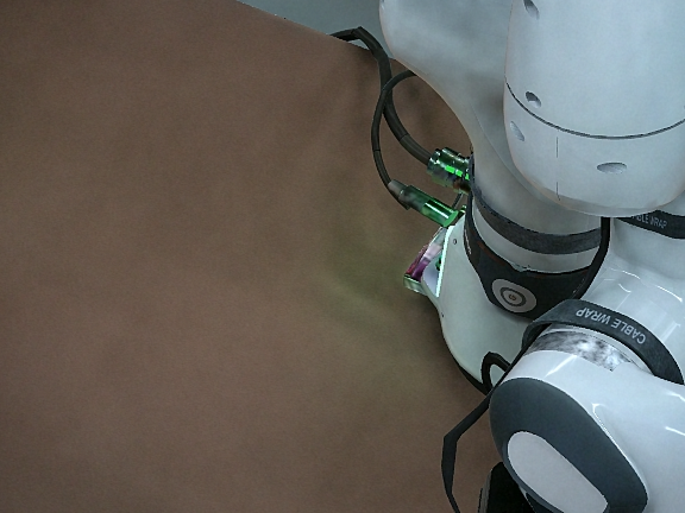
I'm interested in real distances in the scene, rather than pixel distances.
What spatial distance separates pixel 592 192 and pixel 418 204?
57.8cm

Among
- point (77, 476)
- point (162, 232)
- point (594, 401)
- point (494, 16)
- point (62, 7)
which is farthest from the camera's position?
point (62, 7)

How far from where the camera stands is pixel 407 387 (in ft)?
6.21

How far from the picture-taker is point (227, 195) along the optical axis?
78.81 inches

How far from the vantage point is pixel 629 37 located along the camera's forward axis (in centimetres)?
126.9

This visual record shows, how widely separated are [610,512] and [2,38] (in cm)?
83.3

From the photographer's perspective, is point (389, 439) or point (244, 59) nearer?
point (389, 439)

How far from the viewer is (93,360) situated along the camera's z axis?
1.91 metres

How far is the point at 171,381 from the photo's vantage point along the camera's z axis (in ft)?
6.22

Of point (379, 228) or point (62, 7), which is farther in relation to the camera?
point (62, 7)

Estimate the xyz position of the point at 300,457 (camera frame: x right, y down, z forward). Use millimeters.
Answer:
(-31, 149, 1856)

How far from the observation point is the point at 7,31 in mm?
2105

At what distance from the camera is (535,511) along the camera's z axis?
1.59m

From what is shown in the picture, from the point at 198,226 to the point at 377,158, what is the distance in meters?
0.16

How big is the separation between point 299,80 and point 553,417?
669mm

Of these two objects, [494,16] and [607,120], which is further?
[494,16]

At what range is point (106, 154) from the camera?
202.7 centimetres

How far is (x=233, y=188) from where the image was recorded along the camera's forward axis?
6.582ft

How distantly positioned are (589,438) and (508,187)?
282 mm

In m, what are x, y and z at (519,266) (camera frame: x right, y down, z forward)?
(0.124, 0.007, 1.763)

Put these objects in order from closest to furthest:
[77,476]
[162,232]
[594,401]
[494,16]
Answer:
[594,401], [494,16], [77,476], [162,232]

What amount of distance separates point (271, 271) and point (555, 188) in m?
0.64

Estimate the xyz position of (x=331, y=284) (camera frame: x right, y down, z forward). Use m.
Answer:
(-0.009, 0.022, 1.950)
